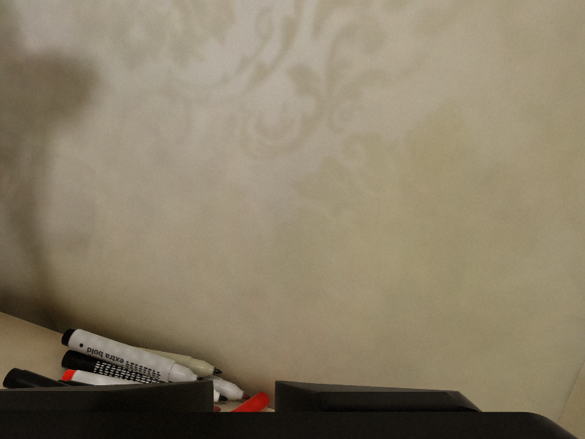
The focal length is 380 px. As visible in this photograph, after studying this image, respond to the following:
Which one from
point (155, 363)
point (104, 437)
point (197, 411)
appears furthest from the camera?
point (155, 363)

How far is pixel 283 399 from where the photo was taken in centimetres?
8.2

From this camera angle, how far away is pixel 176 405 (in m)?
0.07

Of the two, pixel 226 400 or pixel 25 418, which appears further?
pixel 226 400

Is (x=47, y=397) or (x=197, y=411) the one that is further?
(x=197, y=411)

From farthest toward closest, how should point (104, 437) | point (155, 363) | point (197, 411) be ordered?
point (155, 363)
point (197, 411)
point (104, 437)

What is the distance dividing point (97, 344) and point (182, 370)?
77 millimetres

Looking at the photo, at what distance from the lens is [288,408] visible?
7.2 cm

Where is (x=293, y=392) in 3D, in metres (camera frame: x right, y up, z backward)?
(0.000, -0.029, -0.066)

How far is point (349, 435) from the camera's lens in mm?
38

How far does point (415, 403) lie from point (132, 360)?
12.90 inches

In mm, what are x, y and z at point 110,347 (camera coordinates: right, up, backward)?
(-158, -110, -320)

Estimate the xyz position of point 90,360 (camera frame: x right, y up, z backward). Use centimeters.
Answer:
(-17.6, -12.2, -32.2)

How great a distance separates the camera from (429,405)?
0.142 feet

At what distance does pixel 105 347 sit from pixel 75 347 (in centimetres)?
2.7

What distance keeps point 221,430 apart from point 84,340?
34.2 centimetres

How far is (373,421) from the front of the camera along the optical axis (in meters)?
0.04

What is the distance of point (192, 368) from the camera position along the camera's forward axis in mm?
335

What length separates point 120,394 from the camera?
0.155 ft

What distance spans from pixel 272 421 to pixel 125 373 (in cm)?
33.7

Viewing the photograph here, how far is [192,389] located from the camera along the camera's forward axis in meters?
0.08
